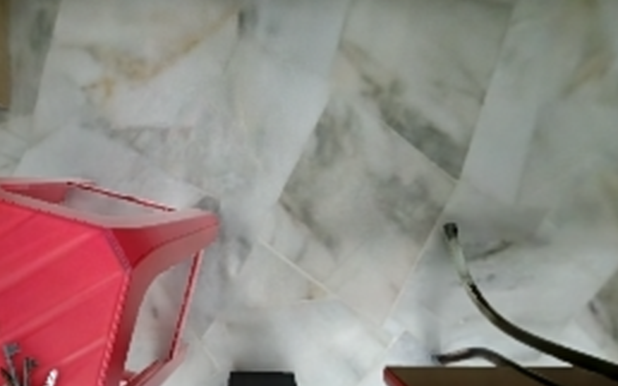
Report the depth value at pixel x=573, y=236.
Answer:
91.8 cm, roughly.
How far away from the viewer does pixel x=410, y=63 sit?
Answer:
The depth is 88.9 cm.
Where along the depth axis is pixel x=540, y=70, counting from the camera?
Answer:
Estimated at 93.3 cm.
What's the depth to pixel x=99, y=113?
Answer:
Close to 76.7 cm.
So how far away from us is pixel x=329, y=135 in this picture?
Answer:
Close to 84.9 cm.
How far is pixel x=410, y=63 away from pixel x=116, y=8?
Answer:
Approximately 65.0 cm.
